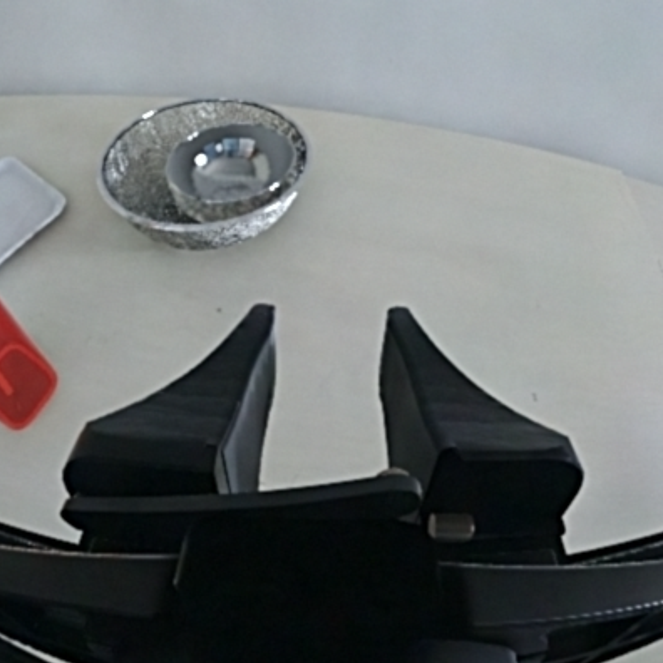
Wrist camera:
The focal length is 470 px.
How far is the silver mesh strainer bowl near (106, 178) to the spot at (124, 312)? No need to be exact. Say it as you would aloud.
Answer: thirteen centimetres
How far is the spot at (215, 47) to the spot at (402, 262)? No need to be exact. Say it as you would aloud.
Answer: forty centimetres
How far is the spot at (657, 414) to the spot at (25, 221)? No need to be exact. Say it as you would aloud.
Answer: seventy-two centimetres
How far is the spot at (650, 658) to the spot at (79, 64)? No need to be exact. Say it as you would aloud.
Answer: one hundred one centimetres
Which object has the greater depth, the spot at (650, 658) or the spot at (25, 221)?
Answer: the spot at (25, 221)
